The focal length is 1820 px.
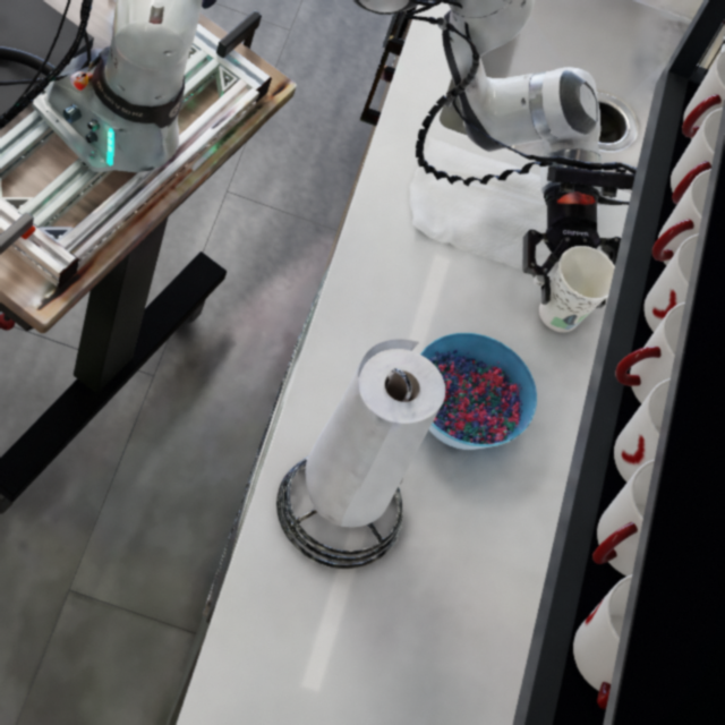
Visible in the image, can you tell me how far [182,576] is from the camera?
3.249 m

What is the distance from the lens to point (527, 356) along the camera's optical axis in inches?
102.14

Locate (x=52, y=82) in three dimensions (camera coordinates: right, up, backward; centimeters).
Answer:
(-46.3, 41.9, -272.6)

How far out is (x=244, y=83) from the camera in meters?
2.845

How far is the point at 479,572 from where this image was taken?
7.889 feet

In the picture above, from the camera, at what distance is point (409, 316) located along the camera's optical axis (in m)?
2.583

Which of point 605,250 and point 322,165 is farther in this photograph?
point 322,165

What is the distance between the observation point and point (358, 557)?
7.719 ft

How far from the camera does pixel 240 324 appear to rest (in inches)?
139.33

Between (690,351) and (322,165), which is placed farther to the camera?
(322,165)

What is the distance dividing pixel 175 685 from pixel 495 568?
3.050ft

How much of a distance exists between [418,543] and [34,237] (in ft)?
2.375

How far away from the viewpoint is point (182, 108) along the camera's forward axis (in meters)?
2.841

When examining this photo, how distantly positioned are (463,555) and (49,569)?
1048 mm

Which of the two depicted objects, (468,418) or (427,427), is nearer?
(427,427)

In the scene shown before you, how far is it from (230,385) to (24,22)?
2.974 feet

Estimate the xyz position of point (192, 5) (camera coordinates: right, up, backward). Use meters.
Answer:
(-0.224, 0.469, -2.392)
